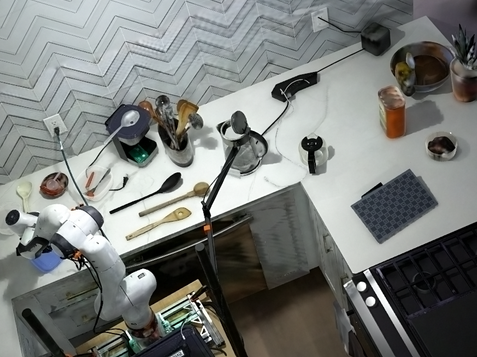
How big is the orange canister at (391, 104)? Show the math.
Real span ≈ 23.7 cm
Endpoints: (391, 85), (393, 138)
Apparent span = √((393 − 391)² + (138 − 85)²) = 53 px
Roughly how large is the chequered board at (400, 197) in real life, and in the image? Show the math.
Real span ≈ 30.2 cm
Endpoints: (363, 222), (422, 184)
Apparent span = √((422 − 363)² + (222 − 184)²) = 70 px
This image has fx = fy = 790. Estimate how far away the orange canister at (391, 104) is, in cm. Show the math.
Distance = focal length × real span / apparent span = 790 × 23.7 / 53 = 353.3 cm
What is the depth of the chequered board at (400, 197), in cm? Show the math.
Distance = focal length × real span / apparent span = 790 × 30.2 / 70 = 340.8 cm
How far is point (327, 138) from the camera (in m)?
3.542
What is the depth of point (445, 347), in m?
2.807
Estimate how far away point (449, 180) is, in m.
3.273
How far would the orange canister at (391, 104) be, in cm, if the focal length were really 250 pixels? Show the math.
Distance = focal length × real span / apparent span = 250 × 23.7 / 53 = 111.8 cm
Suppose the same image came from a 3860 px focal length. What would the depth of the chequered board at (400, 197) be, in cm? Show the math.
Distance = focal length × real span / apparent span = 3860 × 30.2 / 70 = 1665.3 cm
